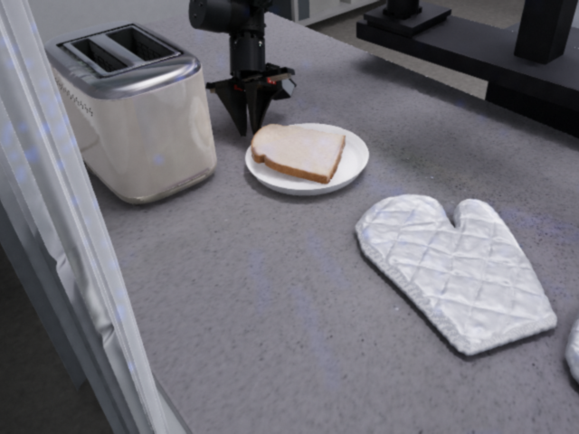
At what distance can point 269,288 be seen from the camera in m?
0.634

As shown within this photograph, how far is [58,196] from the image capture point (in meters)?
0.446

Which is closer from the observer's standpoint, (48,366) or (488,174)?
(488,174)

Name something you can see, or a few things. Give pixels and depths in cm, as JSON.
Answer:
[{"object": "silver oven mitt", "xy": [462, 289], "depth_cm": 59.1}, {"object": "beige toaster", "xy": [156, 99], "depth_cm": 68.7}, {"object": "bread slice", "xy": [286, 152], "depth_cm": 81.6}, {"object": "grey curtain", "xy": [71, 291], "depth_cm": 71.0}]

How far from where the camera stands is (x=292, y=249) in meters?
0.686

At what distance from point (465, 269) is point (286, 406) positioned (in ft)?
0.848

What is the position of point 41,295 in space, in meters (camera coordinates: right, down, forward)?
(-0.576, 0.182, 1.259)

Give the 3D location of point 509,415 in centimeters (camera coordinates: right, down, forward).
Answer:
(20.3, 18.3, 49.2)

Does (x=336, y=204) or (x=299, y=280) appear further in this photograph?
(x=336, y=204)

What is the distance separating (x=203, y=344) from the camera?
576 millimetres

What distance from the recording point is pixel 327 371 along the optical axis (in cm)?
54.0

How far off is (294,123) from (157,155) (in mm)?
294

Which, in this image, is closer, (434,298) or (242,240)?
(434,298)

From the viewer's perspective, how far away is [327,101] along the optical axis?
0.999 meters

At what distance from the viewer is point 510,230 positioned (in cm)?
69.2

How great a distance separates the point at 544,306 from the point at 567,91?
40.0cm

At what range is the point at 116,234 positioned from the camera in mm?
728

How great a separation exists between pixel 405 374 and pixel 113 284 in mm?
342
